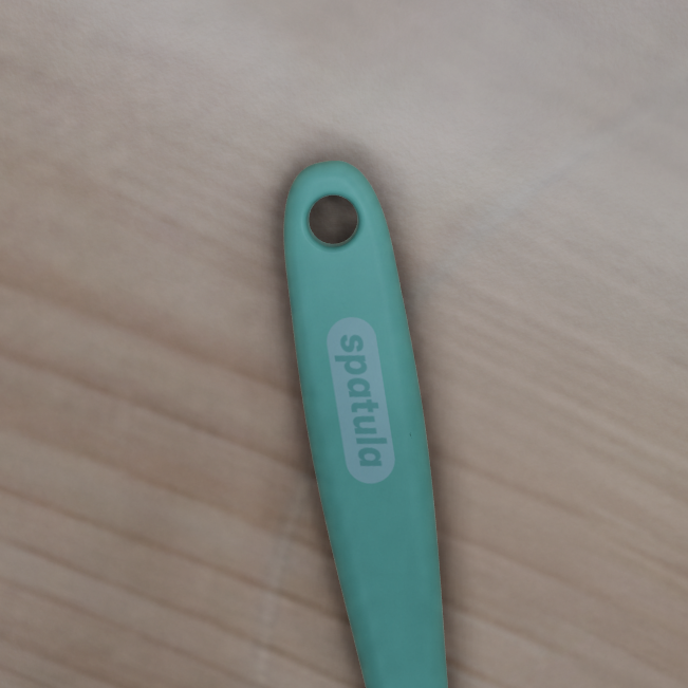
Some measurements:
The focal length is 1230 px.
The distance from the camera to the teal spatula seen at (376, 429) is 18 cm.
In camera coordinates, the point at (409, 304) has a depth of 18 cm.
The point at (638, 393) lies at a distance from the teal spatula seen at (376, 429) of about 4 cm.
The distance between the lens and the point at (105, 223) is 18 cm.
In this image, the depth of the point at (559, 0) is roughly 18 cm.
